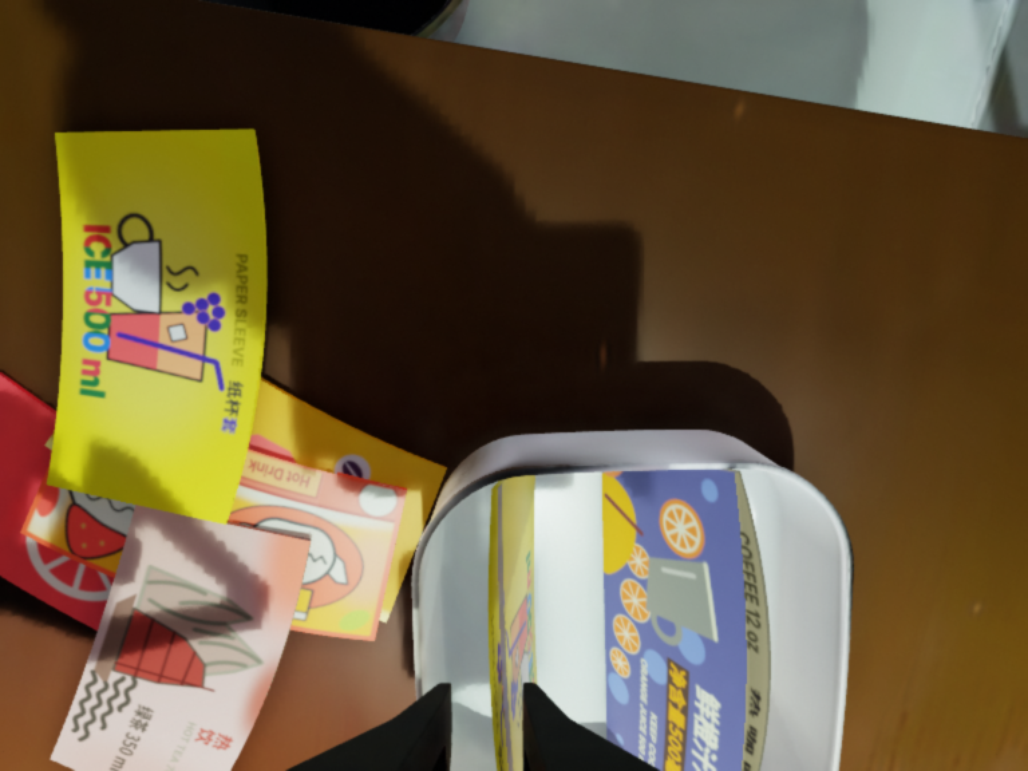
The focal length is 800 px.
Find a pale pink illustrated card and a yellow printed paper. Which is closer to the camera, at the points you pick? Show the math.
Pale pink illustrated card: pixel (138, 699), depth: about 27.1 cm
Yellow printed paper: pixel (125, 315), depth: about 24.3 cm
Compare the depths: 24.3 < 27.1
Closer to the camera: yellow printed paper
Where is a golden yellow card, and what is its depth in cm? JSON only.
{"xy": [297, 443], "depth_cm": 25.7}
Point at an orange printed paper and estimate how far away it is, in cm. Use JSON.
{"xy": [347, 564], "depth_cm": 26.4}
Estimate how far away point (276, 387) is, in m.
0.256
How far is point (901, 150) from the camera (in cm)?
24.8
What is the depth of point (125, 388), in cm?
24.6
